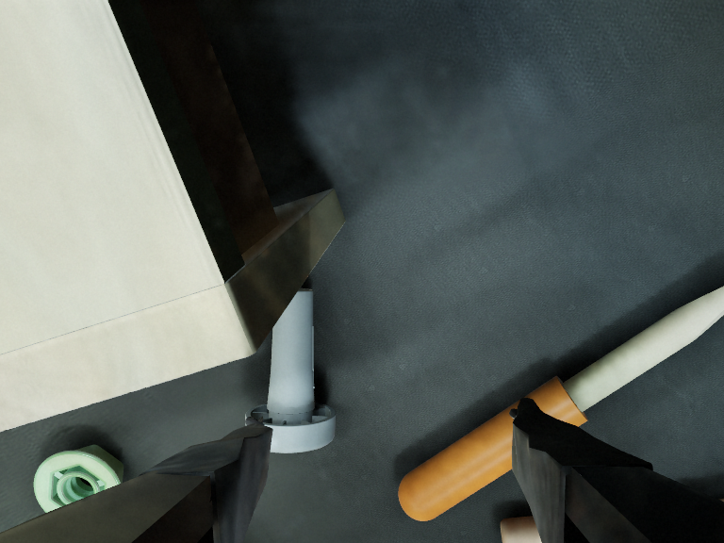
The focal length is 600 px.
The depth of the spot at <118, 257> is 0.096m.
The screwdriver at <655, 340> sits 0.208m from the camera.
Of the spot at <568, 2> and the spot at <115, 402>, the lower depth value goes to the spot at <568, 2>.
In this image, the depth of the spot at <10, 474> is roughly 0.261m.
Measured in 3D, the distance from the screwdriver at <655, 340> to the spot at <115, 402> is 0.208m.
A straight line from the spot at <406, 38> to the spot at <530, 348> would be 0.122m long.
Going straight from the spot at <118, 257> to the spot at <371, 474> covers 0.179m.
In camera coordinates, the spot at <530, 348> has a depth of 0.229m.
